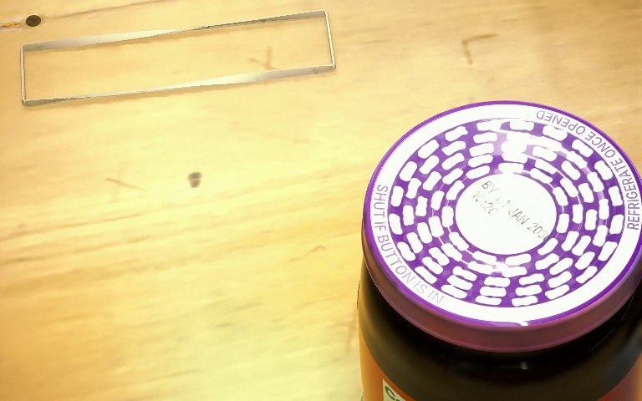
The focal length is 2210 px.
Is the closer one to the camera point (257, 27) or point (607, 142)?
point (607, 142)

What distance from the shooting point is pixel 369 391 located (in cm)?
54.8

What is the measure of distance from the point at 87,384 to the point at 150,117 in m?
0.100

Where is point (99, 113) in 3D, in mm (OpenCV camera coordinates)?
(-70, -28, 702)

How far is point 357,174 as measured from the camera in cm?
68.2

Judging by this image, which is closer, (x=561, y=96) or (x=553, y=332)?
(x=553, y=332)

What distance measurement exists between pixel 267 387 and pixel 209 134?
3.77 inches

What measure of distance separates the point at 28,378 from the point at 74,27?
135 millimetres

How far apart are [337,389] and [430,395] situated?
0.121 metres

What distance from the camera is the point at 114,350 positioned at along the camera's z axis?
0.648 meters

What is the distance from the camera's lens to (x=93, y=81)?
27.96 inches

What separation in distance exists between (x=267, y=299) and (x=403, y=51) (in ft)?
0.340

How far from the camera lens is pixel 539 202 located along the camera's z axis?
511 millimetres

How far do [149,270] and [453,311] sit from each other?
0.628 ft

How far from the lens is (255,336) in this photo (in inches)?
25.52

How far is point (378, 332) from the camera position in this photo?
520 millimetres

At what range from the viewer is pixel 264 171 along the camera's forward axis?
68.4 centimetres

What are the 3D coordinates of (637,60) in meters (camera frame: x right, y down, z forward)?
(0.100, -0.044, 0.702)

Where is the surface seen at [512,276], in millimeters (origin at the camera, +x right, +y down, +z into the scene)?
(43, 17, 498)

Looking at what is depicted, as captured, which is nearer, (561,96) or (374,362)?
(374,362)

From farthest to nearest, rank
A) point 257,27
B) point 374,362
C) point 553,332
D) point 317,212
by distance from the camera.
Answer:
1. point 257,27
2. point 317,212
3. point 374,362
4. point 553,332

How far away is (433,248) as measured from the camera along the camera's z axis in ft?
1.653

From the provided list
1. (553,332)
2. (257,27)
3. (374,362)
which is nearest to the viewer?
(553,332)
